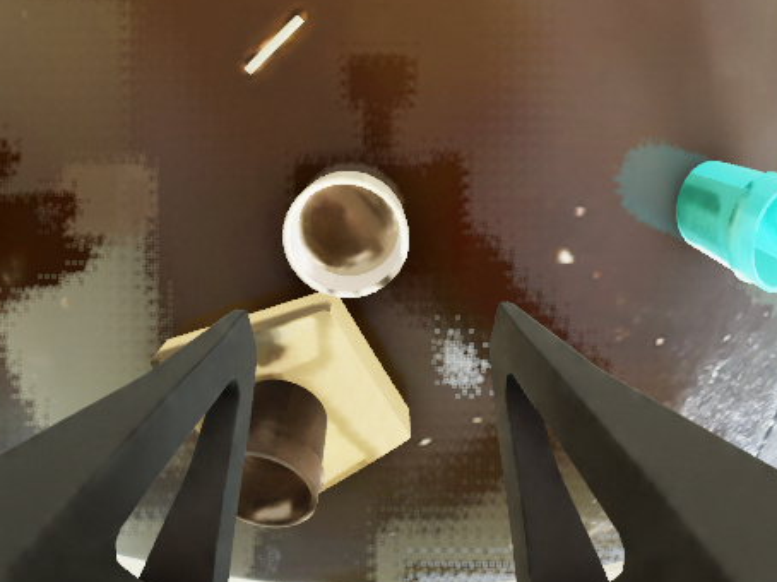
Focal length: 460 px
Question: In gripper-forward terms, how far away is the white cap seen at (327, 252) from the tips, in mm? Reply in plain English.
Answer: In the pointing direction, the distance still to close between the jaws and the white cap seen at (327, 252) is 46 mm.

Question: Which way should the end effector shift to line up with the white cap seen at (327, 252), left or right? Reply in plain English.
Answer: To center on the white cap seen at (327, 252), the arm must translate left.

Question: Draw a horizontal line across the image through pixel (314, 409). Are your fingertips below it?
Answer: No.

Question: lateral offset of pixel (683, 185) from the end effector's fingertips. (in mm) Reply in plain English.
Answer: Measured sideways from the fingers, the position of pixel (683, 185) is 104 mm to the right.

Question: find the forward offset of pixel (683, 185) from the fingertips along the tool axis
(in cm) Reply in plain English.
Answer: The remaining forward travel before the fingers are even with pixel (683, 185) is 5.2 cm.

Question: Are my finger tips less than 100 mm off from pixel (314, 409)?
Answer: yes

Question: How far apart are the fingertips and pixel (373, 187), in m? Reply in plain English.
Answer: From the end effector fingertips to pixel (373, 187) it is 0.043 m.

